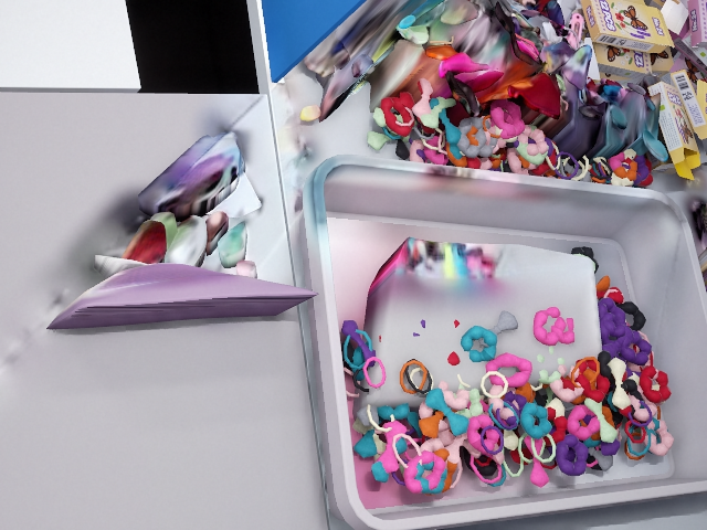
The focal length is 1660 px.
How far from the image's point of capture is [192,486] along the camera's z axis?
1679 millimetres

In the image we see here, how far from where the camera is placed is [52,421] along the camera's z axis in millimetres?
1629

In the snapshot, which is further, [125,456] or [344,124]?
[344,124]

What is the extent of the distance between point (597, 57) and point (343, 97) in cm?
37.8

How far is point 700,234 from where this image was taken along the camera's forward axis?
2.136m

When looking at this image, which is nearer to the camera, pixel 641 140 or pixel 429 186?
pixel 429 186

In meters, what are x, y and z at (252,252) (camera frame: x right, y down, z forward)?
(-0.110, -0.014, 1.801)

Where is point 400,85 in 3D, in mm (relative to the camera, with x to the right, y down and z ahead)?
(54, -206, 1901)

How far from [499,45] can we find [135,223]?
47.8 centimetres

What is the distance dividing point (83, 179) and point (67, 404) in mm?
244

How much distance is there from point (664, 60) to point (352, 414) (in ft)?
2.316

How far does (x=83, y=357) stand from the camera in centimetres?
166.6

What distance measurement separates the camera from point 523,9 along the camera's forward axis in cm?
207.7

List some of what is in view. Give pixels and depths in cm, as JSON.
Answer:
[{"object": "yellow box", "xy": [602, 24], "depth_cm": 207.7}, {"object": "purple wedge", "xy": [118, 292], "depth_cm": 161.4}, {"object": "white paper", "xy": [234, 207], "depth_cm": 180.5}]

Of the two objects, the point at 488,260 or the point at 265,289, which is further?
the point at 488,260

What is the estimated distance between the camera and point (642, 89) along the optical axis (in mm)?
2028

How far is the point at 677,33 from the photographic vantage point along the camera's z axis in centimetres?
217.8

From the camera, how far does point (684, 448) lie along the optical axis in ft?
6.483
